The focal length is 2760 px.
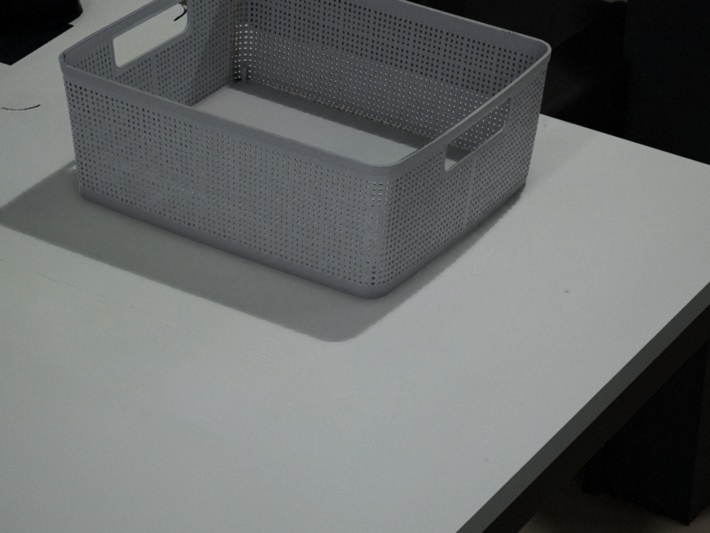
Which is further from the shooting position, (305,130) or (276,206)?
(305,130)

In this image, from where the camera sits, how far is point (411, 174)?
86.45 inches

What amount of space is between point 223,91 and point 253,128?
32.7 cm

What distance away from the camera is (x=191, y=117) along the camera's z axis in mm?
2243

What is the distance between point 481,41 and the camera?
240.8 centimetres

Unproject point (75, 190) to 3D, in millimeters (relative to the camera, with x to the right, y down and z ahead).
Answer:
(-240, -66, 2380)

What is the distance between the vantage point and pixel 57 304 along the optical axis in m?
2.22

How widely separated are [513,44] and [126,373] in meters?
0.49

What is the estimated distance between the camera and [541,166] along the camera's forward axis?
2440 mm

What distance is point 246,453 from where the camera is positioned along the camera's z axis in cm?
204.8

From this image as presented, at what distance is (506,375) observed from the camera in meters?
2.15

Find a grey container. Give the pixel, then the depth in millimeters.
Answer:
[162, 166], 2290 millimeters

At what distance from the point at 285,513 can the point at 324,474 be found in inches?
2.21

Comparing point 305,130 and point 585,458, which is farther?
point 305,130

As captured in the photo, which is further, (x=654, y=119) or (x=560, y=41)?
(x=560, y=41)

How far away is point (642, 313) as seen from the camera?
2.23 m

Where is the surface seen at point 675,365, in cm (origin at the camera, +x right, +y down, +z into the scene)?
(26.3, 8.1, 227.1)

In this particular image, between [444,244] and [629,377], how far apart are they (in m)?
0.21
